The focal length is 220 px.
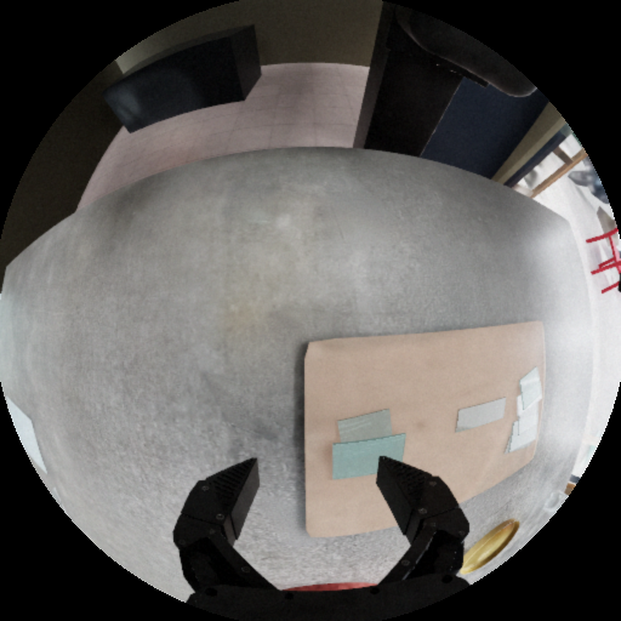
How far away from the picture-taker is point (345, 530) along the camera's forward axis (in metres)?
0.16

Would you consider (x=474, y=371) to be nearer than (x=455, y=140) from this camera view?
Yes

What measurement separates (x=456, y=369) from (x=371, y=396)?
0.10 m

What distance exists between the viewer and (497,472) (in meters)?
0.17

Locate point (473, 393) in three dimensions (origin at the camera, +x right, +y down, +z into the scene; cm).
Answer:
(18.3, 9.3, 18.6)

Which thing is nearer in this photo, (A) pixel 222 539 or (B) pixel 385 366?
(A) pixel 222 539

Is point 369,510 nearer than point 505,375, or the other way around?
point 369,510

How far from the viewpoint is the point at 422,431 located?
180 mm

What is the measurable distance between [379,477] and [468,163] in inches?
63.45

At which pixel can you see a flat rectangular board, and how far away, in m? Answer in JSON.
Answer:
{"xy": [353, 506], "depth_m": 0.165}

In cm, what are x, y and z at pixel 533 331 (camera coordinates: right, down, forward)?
(32.0, 3.1, 19.8)

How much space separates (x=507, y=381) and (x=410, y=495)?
21.9cm

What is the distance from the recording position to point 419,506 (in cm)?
7.2

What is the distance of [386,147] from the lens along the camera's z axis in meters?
0.40

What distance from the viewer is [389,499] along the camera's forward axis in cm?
10.0

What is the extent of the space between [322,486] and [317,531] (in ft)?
0.25

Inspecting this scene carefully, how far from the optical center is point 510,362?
191 millimetres

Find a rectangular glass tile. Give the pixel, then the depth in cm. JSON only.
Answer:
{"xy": [366, 453], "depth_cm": 17.1}

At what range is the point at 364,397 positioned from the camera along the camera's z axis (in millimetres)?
186

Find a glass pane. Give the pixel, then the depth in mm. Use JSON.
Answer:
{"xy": [533, 389], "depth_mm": 178}
